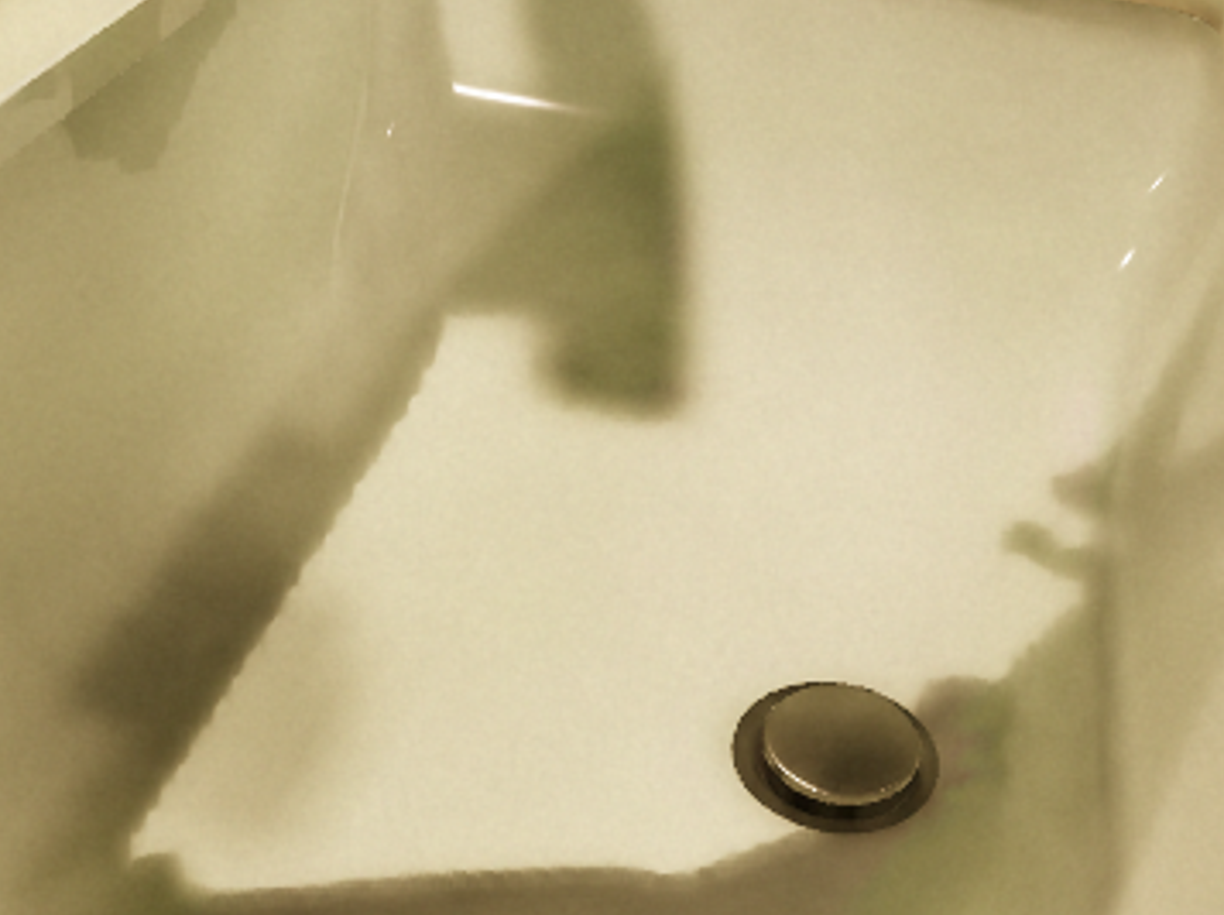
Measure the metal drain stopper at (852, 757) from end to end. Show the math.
Physical size ~ 6.3 cm
Endpoints: (733, 757), (938, 757)
Size in pixels = 938 - 733 = 205 px
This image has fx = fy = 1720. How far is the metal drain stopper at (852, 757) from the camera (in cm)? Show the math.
Distance = focal length * physical size / size in pixels = 1720 * 6.3 / 205 = 52.9 cm
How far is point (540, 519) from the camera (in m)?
0.572
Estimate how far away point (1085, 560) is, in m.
0.586
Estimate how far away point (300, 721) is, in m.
0.479
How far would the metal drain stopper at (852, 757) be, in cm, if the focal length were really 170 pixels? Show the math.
Distance = focal length * physical size / size in pixels = 170 * 6.3 / 205 = 5.2 cm
